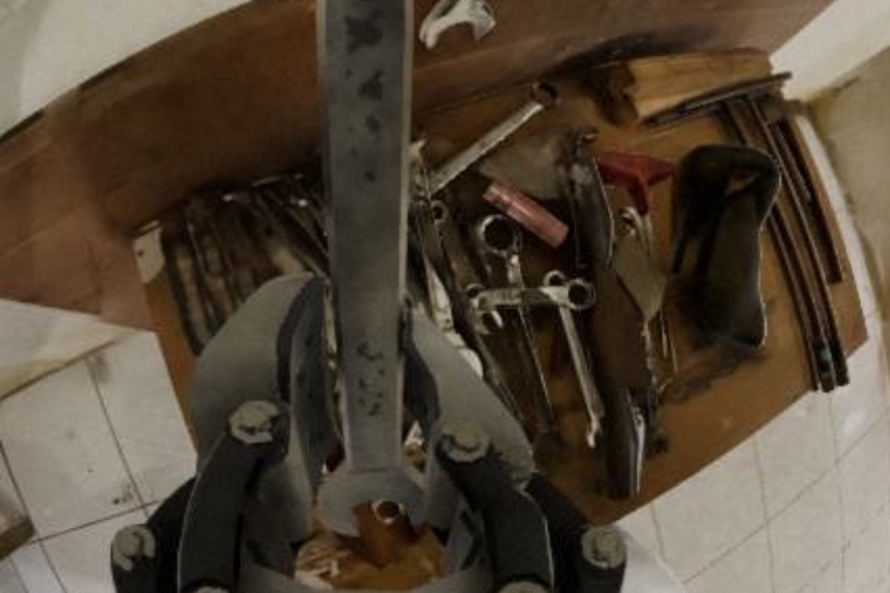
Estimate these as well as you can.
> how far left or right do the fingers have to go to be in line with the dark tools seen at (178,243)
14cm left.
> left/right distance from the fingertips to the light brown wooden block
25cm right.
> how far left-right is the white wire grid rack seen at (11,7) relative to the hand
15cm left.
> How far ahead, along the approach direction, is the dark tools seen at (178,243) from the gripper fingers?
18cm.
